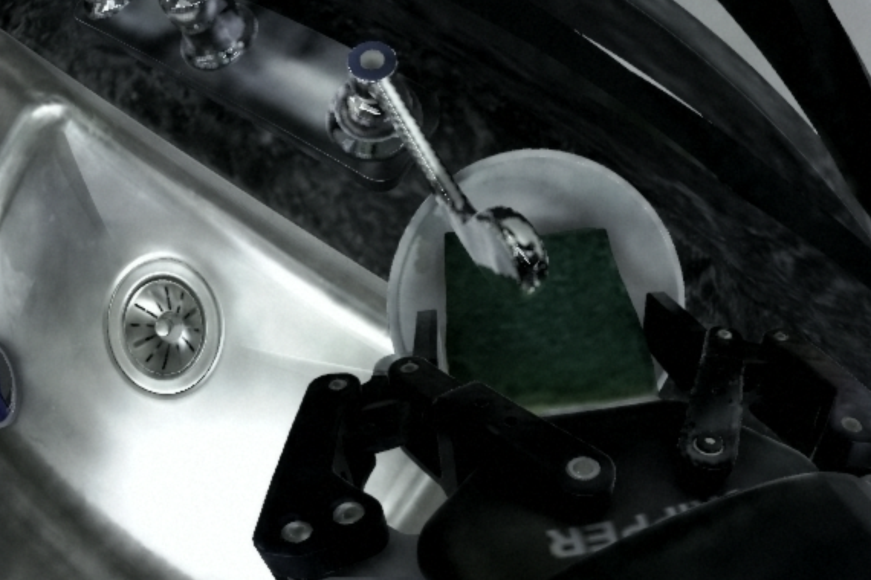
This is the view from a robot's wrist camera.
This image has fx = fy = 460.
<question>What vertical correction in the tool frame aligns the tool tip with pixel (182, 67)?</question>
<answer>11 cm up.</answer>
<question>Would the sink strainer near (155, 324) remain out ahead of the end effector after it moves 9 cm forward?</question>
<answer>Yes.</answer>
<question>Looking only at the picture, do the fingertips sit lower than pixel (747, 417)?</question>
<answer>No.</answer>
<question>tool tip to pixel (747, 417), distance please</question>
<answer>18 cm.</answer>
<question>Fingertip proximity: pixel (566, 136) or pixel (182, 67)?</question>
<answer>Pixel (566, 136).</answer>
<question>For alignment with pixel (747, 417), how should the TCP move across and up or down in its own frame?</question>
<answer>15 cm right, 9 cm down.</answer>
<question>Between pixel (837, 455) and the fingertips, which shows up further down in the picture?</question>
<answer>Pixel (837, 455).</answer>
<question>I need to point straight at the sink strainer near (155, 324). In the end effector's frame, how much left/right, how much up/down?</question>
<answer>29 cm left, 8 cm down.</answer>
